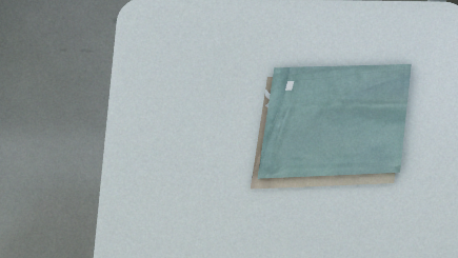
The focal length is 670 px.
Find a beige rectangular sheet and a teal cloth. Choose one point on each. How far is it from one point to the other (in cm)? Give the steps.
Beige rectangular sheet: at (322, 180), depth ≈ 106.8 cm
Teal cloth: at (323, 100), depth ≈ 108.6 cm
Gap in the image plane ≈ 12.8 cm
Depth gap = 108.6 - 106.8 = 1.8 cm
Straight-line distance = √(gap in the image plane² + depth gap²) = √(12.8² + 1.8²) = 12.9 cm
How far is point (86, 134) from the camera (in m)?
2.07
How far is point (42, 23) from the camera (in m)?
2.17
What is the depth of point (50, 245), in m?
2.01
